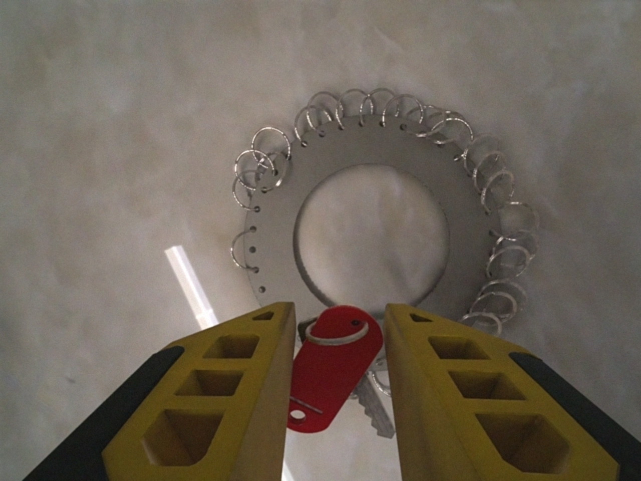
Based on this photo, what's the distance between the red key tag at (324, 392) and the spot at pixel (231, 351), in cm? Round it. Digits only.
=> 4
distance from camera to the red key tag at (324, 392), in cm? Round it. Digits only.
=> 10
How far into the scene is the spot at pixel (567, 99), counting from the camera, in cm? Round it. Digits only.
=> 16
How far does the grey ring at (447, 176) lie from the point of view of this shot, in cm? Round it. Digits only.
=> 16
